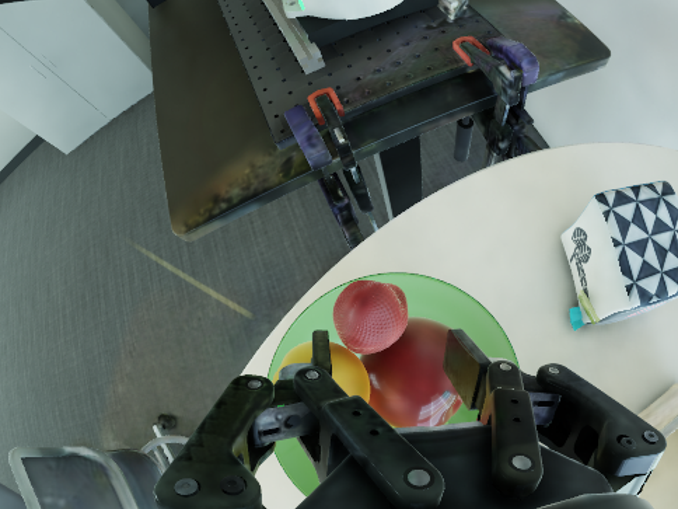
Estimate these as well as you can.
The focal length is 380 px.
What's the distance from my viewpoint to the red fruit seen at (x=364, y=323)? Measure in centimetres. roughly 19.6 centimetres
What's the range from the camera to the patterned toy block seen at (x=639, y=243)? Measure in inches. roughly 7.6 inches
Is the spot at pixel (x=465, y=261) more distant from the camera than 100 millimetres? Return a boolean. true
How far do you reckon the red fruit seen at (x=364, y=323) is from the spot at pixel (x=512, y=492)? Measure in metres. roughly 0.134 metres
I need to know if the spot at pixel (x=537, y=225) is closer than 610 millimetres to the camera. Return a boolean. true
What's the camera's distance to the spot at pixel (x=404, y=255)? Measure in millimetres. roughly 312 millimetres
